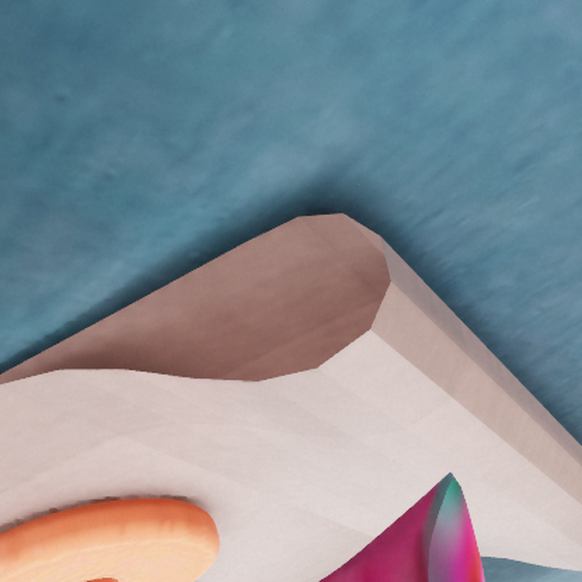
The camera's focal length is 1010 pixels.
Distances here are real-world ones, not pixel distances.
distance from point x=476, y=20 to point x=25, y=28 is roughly 7.7 centimetres
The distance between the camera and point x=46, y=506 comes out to 29.3 centimetres.
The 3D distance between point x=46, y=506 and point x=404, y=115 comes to 16.8 centimetres.
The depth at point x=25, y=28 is 14.5 centimetres.
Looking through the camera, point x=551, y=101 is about 20.1 centimetres away.
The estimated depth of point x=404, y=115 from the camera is 19.1 centimetres.
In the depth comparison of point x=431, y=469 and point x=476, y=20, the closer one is point x=476, y=20.
